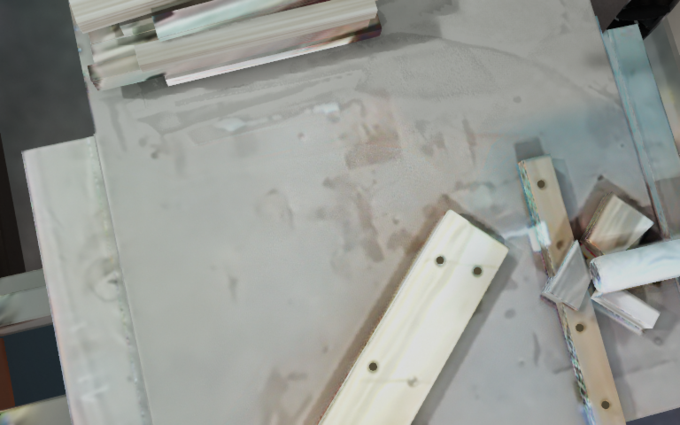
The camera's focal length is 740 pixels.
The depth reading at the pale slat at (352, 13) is 631 mm.
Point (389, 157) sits 677 mm from the camera.
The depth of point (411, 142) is 680 mm.
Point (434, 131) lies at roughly 684 mm from the camera.
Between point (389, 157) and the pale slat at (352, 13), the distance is 131 mm.
